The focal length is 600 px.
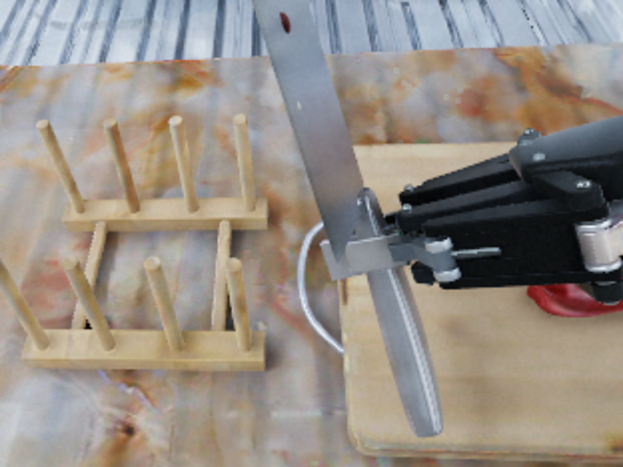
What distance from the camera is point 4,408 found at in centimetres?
36.6

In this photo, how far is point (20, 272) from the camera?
42.8cm

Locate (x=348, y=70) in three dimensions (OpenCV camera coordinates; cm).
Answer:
(2.9, -15.9, 58.0)

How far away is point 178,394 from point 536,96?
40.1 cm

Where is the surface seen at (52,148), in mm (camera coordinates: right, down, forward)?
(-181, -59, 389)

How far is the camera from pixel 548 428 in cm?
36.2

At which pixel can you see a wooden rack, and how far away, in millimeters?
[120,346], 378 millimeters

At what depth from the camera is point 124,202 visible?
45.1 centimetres

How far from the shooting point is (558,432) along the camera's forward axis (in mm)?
361

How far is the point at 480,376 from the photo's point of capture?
37.8 cm

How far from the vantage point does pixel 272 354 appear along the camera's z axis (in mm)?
398

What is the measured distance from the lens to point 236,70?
1.899ft

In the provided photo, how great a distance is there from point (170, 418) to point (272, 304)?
0.334ft

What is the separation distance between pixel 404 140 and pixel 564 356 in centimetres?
21.5

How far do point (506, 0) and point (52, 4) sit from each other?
51.5 centimetres
